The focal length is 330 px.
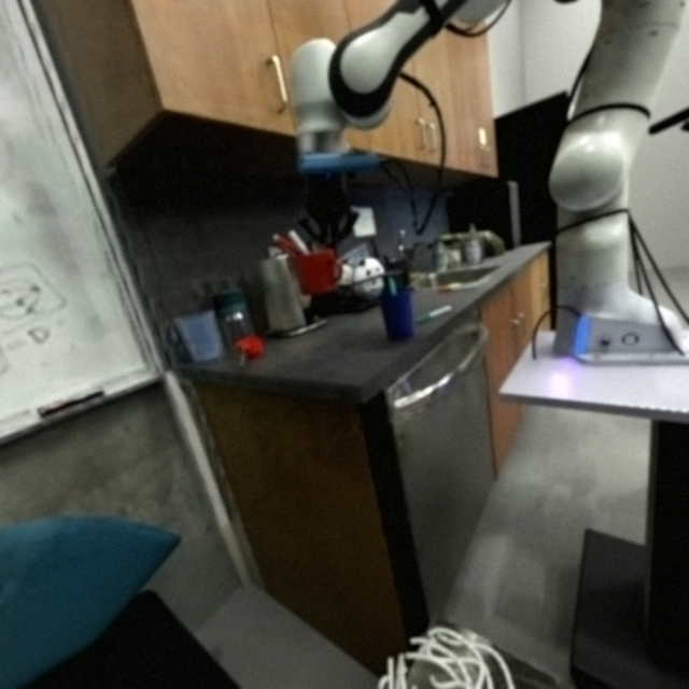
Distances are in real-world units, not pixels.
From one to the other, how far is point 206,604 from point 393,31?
154.5 cm

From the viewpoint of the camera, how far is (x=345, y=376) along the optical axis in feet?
1.899

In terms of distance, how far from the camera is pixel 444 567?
0.874 m

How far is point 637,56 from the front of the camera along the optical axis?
0.487 meters

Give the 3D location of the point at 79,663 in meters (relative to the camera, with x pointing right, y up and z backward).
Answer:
(-0.476, -0.573, -0.587)

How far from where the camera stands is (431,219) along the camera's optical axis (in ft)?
7.236

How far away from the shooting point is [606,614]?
0.791 m

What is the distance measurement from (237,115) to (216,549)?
1.283 m

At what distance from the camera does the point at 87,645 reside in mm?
563

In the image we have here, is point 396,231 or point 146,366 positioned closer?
point 146,366

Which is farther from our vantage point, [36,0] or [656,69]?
[36,0]

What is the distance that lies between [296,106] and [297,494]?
2.653ft

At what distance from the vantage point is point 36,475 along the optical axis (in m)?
0.765

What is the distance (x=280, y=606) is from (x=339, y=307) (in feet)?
3.406

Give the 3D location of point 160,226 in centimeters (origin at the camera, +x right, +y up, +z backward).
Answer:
(-48.6, 31.2, -86.6)

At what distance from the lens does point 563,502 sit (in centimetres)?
125.9

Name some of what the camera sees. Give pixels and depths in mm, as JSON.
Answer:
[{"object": "translucent blue cup", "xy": [202, 350], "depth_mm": 858}, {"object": "red cup", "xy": [315, 272], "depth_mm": 639}]
